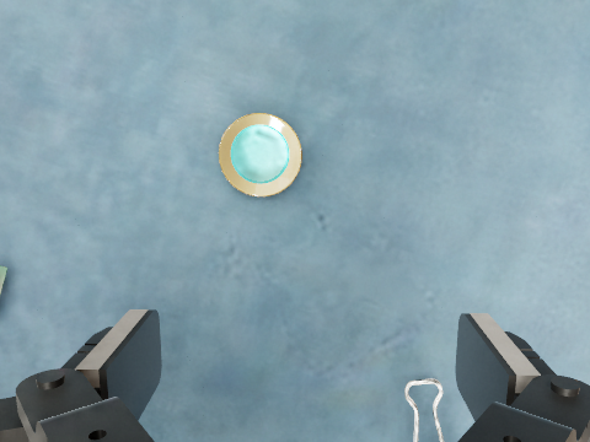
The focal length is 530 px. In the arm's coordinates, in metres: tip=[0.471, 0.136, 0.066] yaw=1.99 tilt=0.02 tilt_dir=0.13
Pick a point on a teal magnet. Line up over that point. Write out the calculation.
Teal magnet: at (258, 155)
Going straight down, the gripper lands at: (310, 272)
Gap right in the picture ≈ -0.019 m
Gap up in the picture ≈ 0.047 m
Picture right, in the arm's axes = (cos(yaw), sin(yaw)) = (cos(1.99), sin(1.99)) = (-0.407, 0.913)
Picture up, in the arm's axes = (-sin(yaw), cos(yaw)) = (-0.913, -0.407)
Move = gap right × picture right + gap up × picture up = -0.019 × (-0.407, 0.913) + 0.047 × (-0.913, -0.407) = (-0.035, -0.036) m
Target = tip + move = (0.471, 0.136) + (-0.035, -0.036) = (0.436, 0.100) m
Length of the move = √((-0.035)² + (-0.036)²) = 0.050 m
Already lined up (within 0.02 m)? 0.050 ≥ 0.02, so no
